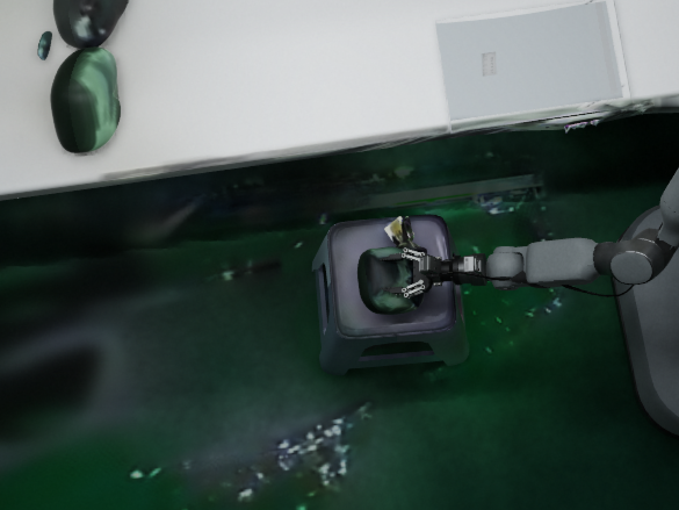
- how far between the flat gray rectangle at pixel (551,76) and the spot at pixel (395,336)
Use m. Leave out the unit.
= 0.72
- Please verify whether the lens is less than 5 metres from the spot at pixel (413,289).
= Yes.
- What's the camera's distance to the flat gray rectangle at pixel (551,76) (m)? Leave out the unit.
= 3.57
- How far is it from the spot at pixel (355,315) over to the spot at pixel (642,248) (m)? Leave out the unit.
= 0.76
- what is distance of the spot at pixel (355,315) to the camera
Use m. Leave out the unit.
= 3.70
